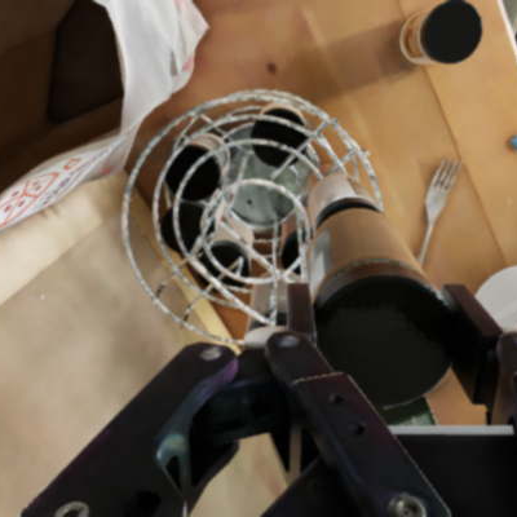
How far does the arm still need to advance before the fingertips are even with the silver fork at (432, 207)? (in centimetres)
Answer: Approx. 35 centimetres.
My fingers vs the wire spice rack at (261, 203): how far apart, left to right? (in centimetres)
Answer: 5 centimetres left.
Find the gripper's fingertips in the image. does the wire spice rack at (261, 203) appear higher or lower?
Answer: Higher.
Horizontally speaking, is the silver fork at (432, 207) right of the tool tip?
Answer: Yes.
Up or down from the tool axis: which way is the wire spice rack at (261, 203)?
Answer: Down.
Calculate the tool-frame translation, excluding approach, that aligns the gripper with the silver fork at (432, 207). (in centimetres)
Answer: 12 centimetres right; 5 centimetres down.
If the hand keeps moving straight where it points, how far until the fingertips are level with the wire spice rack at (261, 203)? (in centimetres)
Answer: Approx. 34 centimetres.
